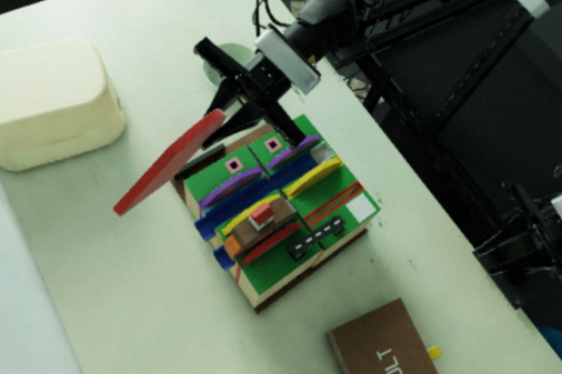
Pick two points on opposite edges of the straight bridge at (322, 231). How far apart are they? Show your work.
Actual span: about 10.1 cm
Edge pixels: (291, 252), (342, 219)
Span in the image = sqrt((342 - 291)^2 + (252 - 219)^2) = 61 px
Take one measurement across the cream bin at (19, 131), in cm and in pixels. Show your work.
Actual span: about 21.5 cm
Edge pixels: (26, 47), (57, 160)
Span in the image = sqrt((57 - 26)^2 + (160 - 47)^2) = 117 px
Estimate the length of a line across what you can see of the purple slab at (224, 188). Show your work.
Actual span: about 11.4 cm
Edge pixels: (201, 203), (259, 167)
Span in the image = sqrt((259 - 201)^2 + (203 - 167)^2) = 68 px
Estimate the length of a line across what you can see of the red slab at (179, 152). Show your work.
Actual span: about 13.9 cm
Edge pixels: (117, 215), (221, 111)
Span in the image = sqrt((221 - 117)^2 + (215 - 111)^2) = 147 px
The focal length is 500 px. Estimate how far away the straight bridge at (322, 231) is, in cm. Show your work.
Depth = focal length * actual span / span in the image = 500 * 10.1 / 61 = 82.8 cm
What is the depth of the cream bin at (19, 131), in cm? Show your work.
Depth = focal length * actual span / span in the image = 500 * 21.5 / 117 = 91.9 cm
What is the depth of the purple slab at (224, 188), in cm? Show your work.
Depth = focal length * actual span / span in the image = 500 * 11.4 / 68 = 83.8 cm
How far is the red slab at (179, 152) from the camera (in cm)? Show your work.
Depth = focal length * actual span / span in the image = 500 * 13.9 / 147 = 47.3 cm
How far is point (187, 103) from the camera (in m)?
1.06
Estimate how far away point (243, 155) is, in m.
0.88
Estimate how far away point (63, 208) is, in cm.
91.6
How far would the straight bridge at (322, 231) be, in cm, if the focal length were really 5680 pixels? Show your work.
Depth = focal length * actual span / span in the image = 5680 * 10.1 / 61 = 940.5 cm
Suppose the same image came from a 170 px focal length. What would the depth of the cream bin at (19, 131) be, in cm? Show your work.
Depth = focal length * actual span / span in the image = 170 * 21.5 / 117 = 31.2 cm
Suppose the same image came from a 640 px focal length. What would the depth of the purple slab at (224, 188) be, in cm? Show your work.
Depth = focal length * actual span / span in the image = 640 * 11.4 / 68 = 107.3 cm
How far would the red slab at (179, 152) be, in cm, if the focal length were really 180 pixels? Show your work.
Depth = focal length * actual span / span in the image = 180 * 13.9 / 147 = 17.0 cm
